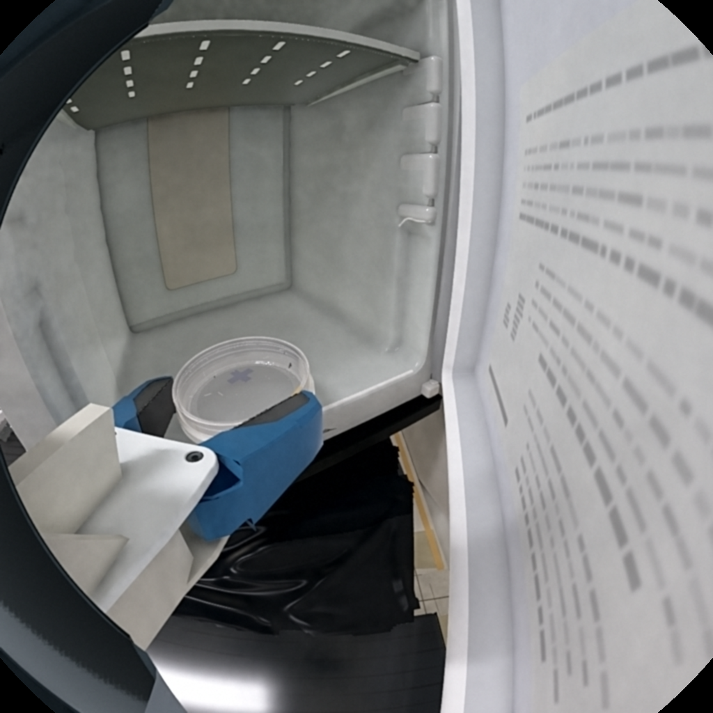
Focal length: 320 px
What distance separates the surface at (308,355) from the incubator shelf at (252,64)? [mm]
251 mm
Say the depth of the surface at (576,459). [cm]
7.3 cm
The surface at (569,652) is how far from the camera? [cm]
4.4 cm
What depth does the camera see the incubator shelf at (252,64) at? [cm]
15.6 cm
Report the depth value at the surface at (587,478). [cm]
6.5 cm
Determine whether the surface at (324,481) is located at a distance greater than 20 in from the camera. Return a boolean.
false
